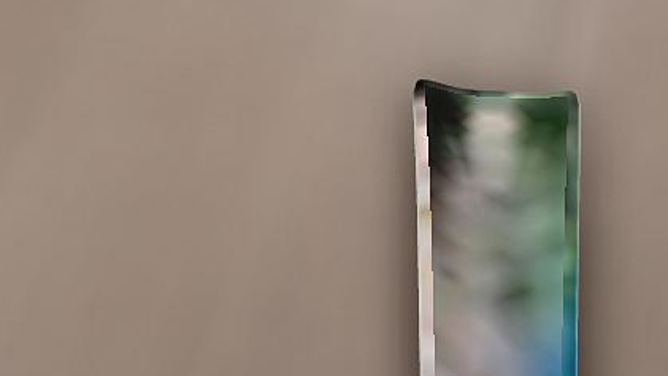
The spot at (30, 275) has a depth from the camera of 22 cm.
The distance between the lens and the spot at (532, 165) is 18 cm.
The spot at (151, 372) has a depth from the camera of 20 cm.
